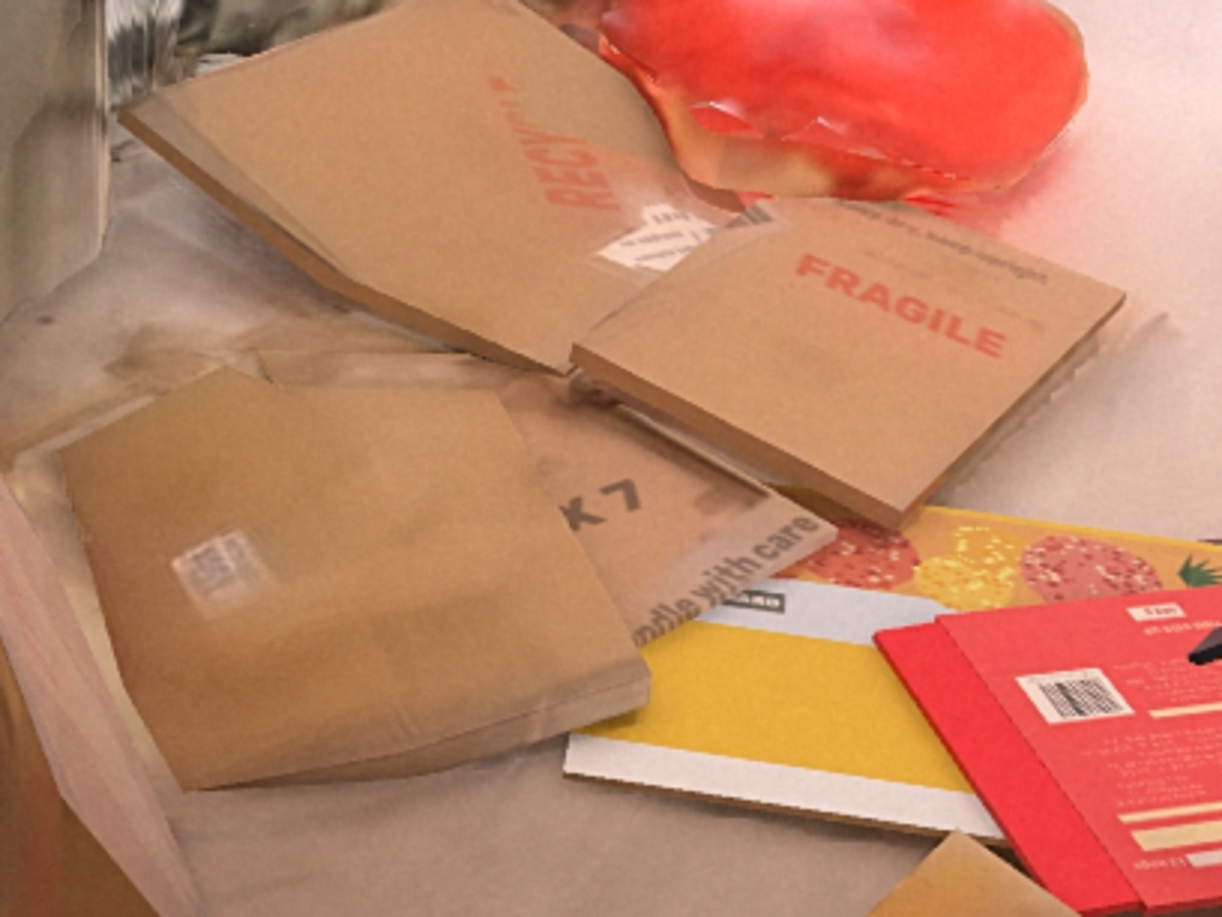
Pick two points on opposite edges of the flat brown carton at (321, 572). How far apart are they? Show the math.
Physical size ≈ 25.3 cm
Edge pixels: (111, 641), (554, 496)
Size in the image = √((554 - 111)² + (641 - 496)²) = 466 px
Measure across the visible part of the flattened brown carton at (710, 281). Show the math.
Physical size ≈ 58.1 cm
Edge pixels: (251, 56), (1002, 425)
Size in the image = √((1002 - 251)² + (425 - 56)²) = 837 px
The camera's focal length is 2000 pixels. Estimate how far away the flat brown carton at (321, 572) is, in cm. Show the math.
Depth = focal length × physical size / size in the image = 2000 × 25.3 / 466 = 108.6 cm
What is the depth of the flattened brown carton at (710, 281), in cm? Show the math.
Depth = focal length × physical size / size in the image = 2000 × 58.1 / 837 = 138.8 cm
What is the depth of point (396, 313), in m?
1.279
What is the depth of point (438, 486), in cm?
110.0
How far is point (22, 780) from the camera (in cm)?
67.2
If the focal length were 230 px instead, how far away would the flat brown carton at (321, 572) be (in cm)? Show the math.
Depth = focal length × physical size / size in the image = 230 × 25.3 / 466 = 12.5 cm
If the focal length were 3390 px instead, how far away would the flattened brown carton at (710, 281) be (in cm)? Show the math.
Depth = focal length × physical size / size in the image = 3390 × 58.1 / 837 = 235.3 cm
